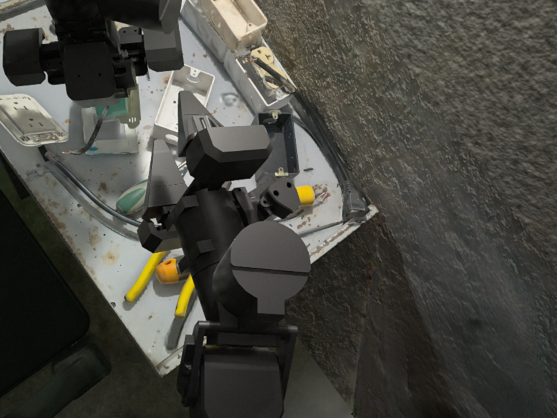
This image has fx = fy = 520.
The distance from the camera to the black cord at (358,205) is 0.773 m.
The yellow handled pliers at (148,272) has a depth from the camera of 0.683 m.
The range from the camera to point (27,403) is 0.657 m.
The camera is separated from point (70,104) by 0.729 m.
The 3D distance between the yellow handled pliers at (148,272) and the black cord at (358,205) comes to 0.315 m.
In the depth comparison of point (222,149) and point (45,280), the closer one is point (222,149).
The camera is separated from point (221,394) by 0.374 m.
The estimated depth of point (523,146) from the camera is 0.545 m.
